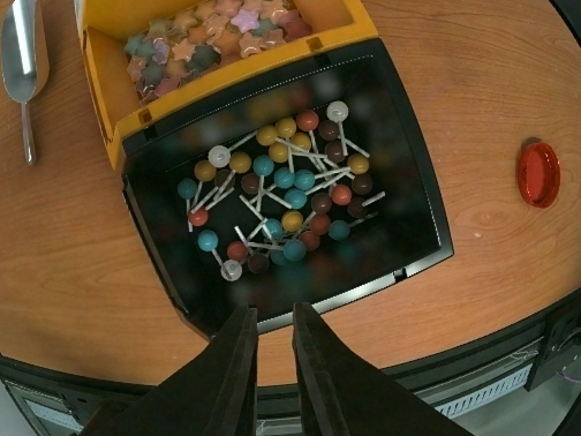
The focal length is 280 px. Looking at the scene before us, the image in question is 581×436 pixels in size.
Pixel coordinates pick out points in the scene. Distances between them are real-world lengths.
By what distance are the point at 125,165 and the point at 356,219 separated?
159 mm

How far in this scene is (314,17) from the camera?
159mm

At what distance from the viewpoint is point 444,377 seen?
0.242 meters

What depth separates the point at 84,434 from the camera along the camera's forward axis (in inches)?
6.38

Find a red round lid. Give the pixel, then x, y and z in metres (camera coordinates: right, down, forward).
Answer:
[537,172], at (0.253, -0.044, 0.209)

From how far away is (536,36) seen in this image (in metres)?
0.185

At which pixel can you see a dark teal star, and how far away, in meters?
[201, 52], 0.170 meters

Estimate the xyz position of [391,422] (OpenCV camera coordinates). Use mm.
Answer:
(16, 32, 34)

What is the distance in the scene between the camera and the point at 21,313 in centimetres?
22.0

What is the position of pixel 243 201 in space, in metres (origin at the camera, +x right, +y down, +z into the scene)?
(-0.033, -0.012, 0.197)

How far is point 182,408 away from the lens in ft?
0.124

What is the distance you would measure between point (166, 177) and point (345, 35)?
0.156 m

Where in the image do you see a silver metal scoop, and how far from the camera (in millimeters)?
(20,62), 156 millimeters

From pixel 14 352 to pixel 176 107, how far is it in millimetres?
432

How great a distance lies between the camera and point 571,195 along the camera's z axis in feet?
0.710

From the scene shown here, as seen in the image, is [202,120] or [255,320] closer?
[255,320]

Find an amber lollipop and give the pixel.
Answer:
(239, 164)

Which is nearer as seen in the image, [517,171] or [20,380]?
[517,171]

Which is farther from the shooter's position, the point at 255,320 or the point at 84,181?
the point at 84,181

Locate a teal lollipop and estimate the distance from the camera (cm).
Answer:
(208,239), 19.2 cm

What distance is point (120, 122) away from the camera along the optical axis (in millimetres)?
118

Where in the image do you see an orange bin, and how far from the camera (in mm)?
(129,6), 138 mm

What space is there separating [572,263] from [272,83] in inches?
15.90
